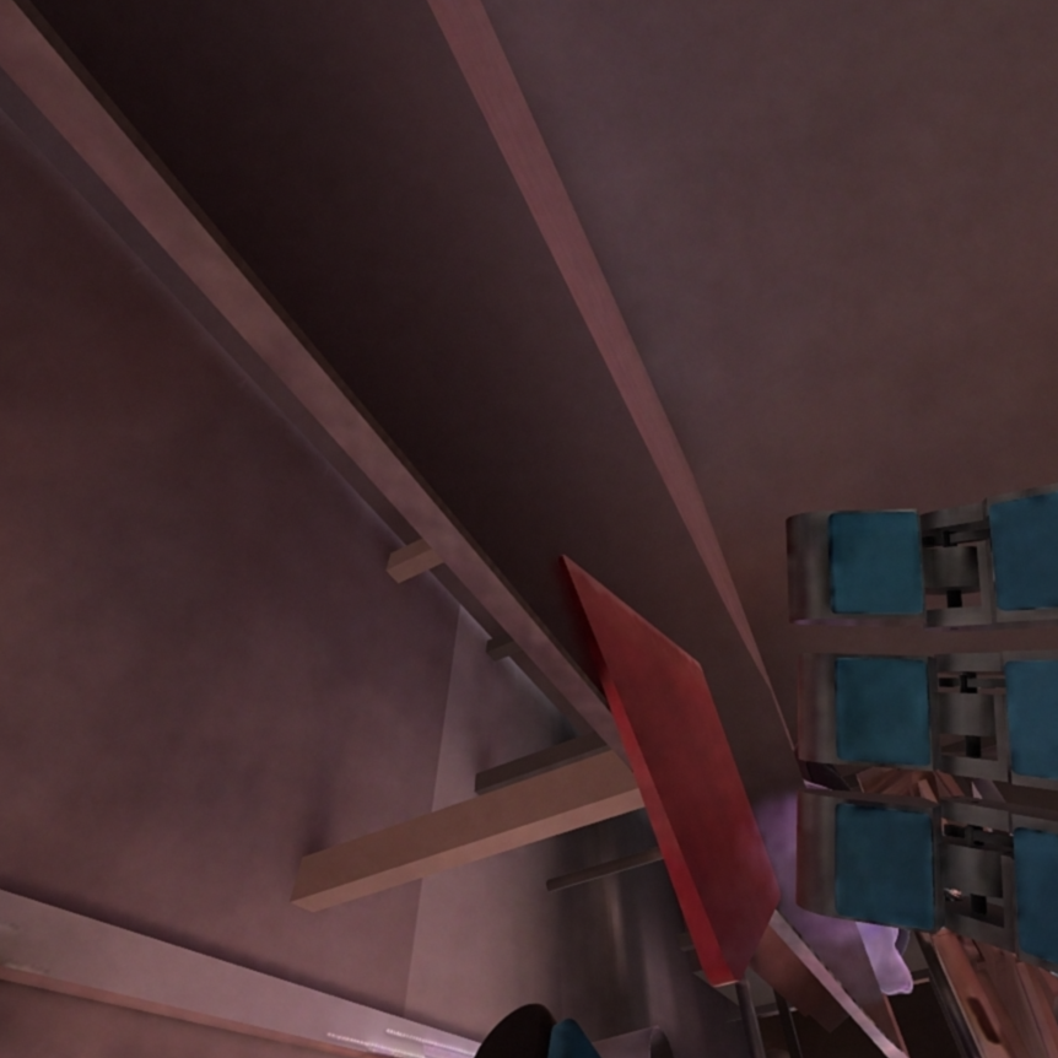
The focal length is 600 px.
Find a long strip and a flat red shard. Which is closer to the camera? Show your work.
Long strip: at (57, 942), depth ~ 63.3 cm
Flat red shard: at (692, 746), depth ~ 13.8 cm
Comparison: 13.8 < 63.3
Closer: flat red shard
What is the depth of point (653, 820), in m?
0.097
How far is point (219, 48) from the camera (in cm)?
6.4
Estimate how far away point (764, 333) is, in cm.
136.4
